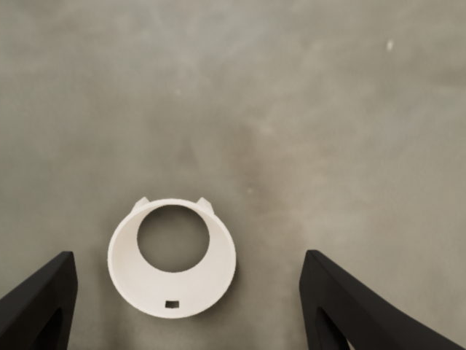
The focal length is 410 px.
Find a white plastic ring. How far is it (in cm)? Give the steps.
Location: (213, 278)
Edges: (107, 257), (235, 258)
Apparent size = sqrt((235 - 107)^2 + (258 - 257)^2) = 128 px
Actual size: about 3.8 cm
Depth = focal length * actual size / apparent size = 410 * 3.8 / 128 = 12.2 cm
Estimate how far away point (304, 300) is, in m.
0.111
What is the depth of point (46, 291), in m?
0.091
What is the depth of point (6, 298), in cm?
8.3
